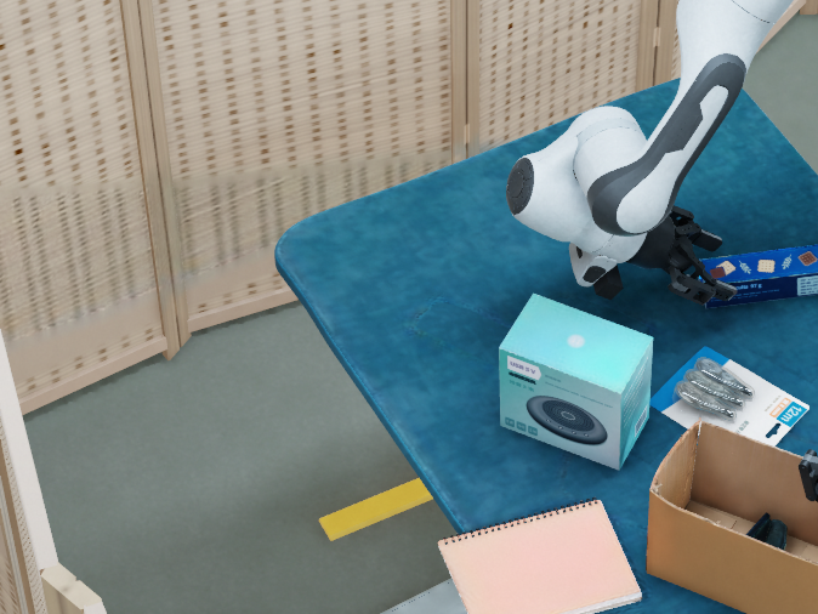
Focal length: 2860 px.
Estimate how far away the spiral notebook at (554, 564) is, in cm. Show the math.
Real size ≈ 20.3 cm
Edge pixels: (457, 591), (621, 547)
Size in the image = √((621 − 457)² + (591 − 547)²) = 170 px
Distance = focal length × real size ÷ size in the image = 2860 × 20.3 ÷ 170 = 341.5 cm
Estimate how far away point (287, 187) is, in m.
4.333
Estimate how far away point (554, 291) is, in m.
3.661
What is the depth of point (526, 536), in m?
3.394
